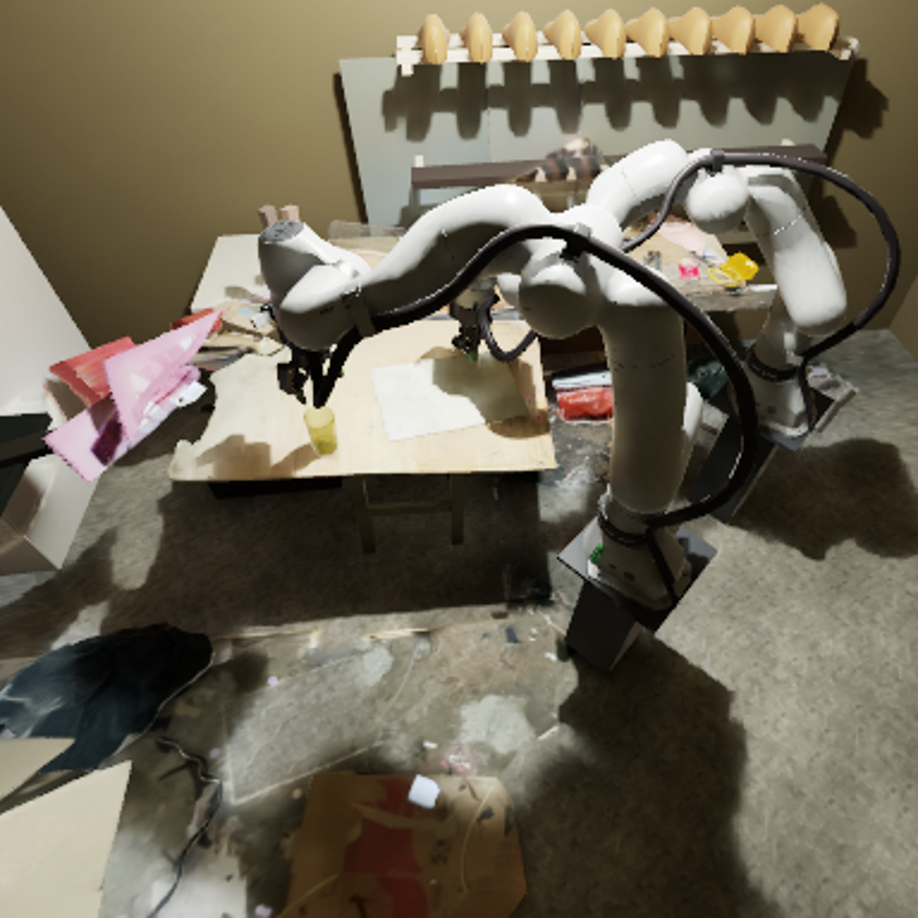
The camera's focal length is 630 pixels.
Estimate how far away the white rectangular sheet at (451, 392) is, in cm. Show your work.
Actual span: about 33.1 cm
Edge pixels: (380, 405), (513, 381)
Span in the image = sqrt((513 - 380)^2 + (405 - 381)^2) = 135 px
Depth = focal length * actual span / span in the image = 630 * 33.1 / 135 = 154.5 cm
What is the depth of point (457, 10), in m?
1.56
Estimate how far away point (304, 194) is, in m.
1.85
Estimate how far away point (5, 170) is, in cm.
170.0
